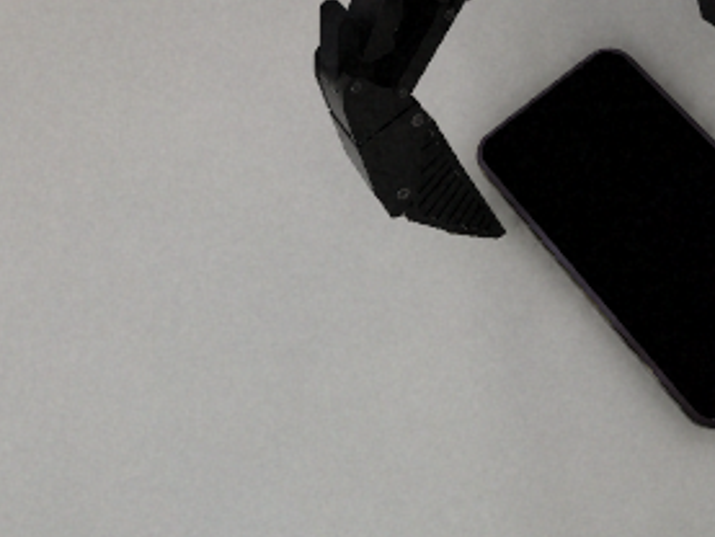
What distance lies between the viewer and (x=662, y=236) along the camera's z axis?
1.166 ft

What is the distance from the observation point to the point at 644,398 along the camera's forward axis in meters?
0.36

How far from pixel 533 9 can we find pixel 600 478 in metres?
0.21

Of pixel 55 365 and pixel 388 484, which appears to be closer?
pixel 388 484

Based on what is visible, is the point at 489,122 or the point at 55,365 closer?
the point at 489,122

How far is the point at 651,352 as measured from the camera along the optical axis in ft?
1.13

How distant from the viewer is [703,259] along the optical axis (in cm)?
34.9

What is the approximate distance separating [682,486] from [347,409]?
13.8cm

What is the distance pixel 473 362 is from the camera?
1.244 ft

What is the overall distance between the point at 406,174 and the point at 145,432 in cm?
19.8

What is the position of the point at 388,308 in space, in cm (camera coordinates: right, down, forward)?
(1.4, 1.8, 39.6)

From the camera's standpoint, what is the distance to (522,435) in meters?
0.37

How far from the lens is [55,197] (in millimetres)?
463

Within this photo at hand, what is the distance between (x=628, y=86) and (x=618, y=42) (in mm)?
32

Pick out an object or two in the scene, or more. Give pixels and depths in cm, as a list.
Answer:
- black smartphone (693, 300): 34.6 cm

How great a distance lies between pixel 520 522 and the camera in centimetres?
35.8

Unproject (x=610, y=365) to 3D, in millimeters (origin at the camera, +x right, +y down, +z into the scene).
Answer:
(102, 39, 363)

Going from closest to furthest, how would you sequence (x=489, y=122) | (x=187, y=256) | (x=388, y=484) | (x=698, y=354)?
1. (x=698, y=354)
2. (x=388, y=484)
3. (x=489, y=122)
4. (x=187, y=256)
